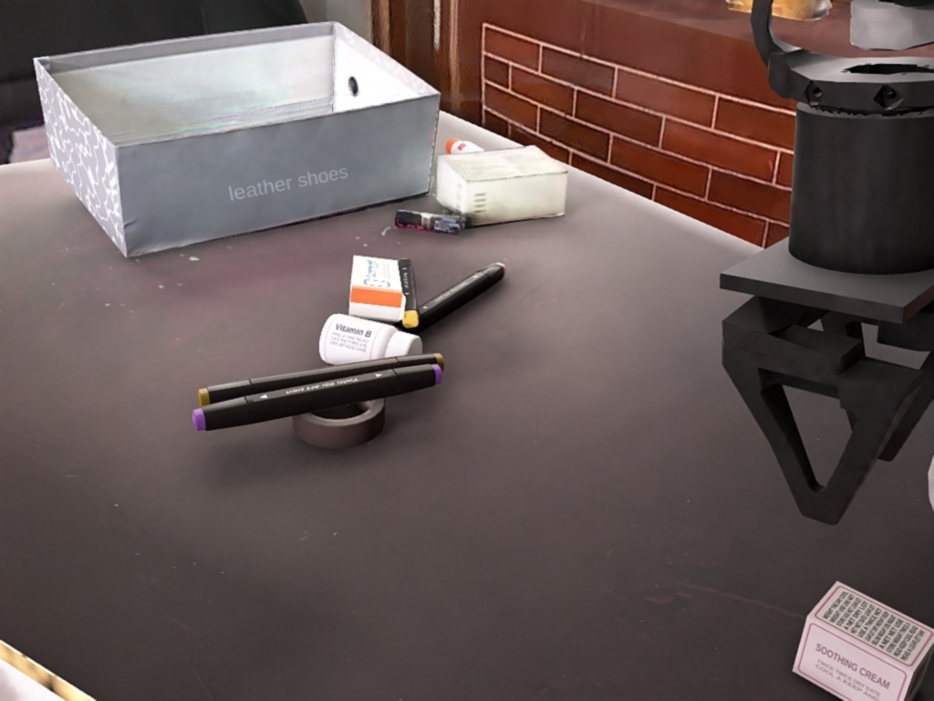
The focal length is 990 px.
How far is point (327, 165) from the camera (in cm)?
87.0
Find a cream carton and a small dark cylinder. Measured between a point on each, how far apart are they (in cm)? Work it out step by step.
Cream carton: at (492, 193), depth ≈ 89.2 cm
Small dark cylinder: at (427, 223), depth ≈ 87.6 cm
Gap in the image plane ≈ 6.4 cm
Depth gap = 89.2 - 87.6 = 1.6 cm
Total distance = √(gap in the image plane² + depth gap²) = √(6.4² + 1.6²) = 6.6 cm
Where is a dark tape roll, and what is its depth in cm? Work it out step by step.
Position in the image: (373, 424)
Opposite edges: (297, 436), (384, 419)
Apparent span = √((384 - 297)² + (436 - 419)²) = 89 px
Physical span ≈ 5.2 cm
Distance from the camera = focal length · physical span / apparent span = 990 · 5.2 / 89 = 57.8 cm
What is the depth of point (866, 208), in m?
0.34
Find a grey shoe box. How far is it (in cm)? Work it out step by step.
Position in the image: (171, 120)
Opposite edges: (51, 162), (440, 105)
Apparent span = √((440 - 51)² + (162 - 105)²) = 393 px
Physical span ≈ 34.9 cm
Distance from the camera = focal length · physical span / apparent span = 990 · 34.9 / 393 = 87.9 cm
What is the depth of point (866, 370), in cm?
34.0
